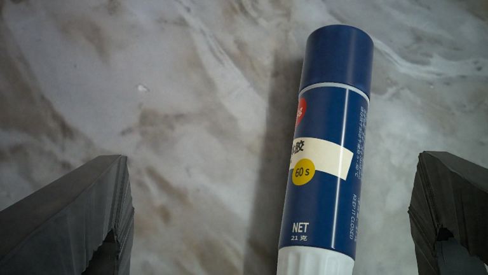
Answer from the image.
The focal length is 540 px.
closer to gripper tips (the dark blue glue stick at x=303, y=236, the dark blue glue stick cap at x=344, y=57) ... The dark blue glue stick.
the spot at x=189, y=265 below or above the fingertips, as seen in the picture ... Below.
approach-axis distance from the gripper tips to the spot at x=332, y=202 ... 6.1 cm.
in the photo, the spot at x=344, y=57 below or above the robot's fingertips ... Above.
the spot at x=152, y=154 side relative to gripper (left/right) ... Left.
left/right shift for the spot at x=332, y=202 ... Right 2.3 cm.
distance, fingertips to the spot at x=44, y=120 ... 12.5 cm.
